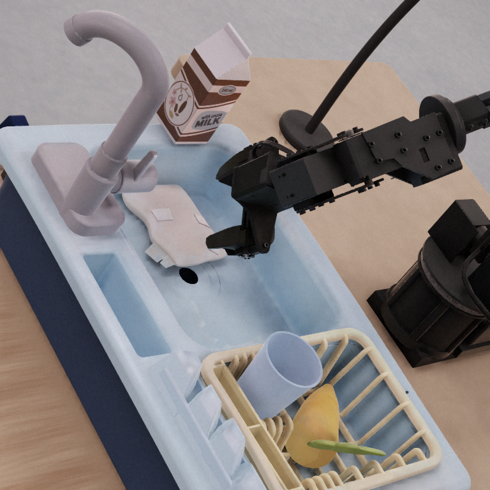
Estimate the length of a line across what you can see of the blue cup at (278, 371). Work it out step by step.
True size ≈ 4.5 cm
Endpoints: (261, 348), (297, 398)
Size in pixels = √((297 - 261)² + (398 - 348)²) = 62 px
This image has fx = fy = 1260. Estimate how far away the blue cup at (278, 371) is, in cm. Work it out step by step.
Depth = focal length × true size / size in pixels = 1260 × 4.5 / 62 = 91.5 cm
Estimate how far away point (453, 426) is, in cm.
122.7
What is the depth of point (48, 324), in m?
0.969
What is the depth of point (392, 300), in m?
1.258
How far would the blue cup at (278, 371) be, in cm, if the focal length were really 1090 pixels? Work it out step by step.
Depth = focal length × true size / size in pixels = 1090 × 4.5 / 62 = 79.1 cm
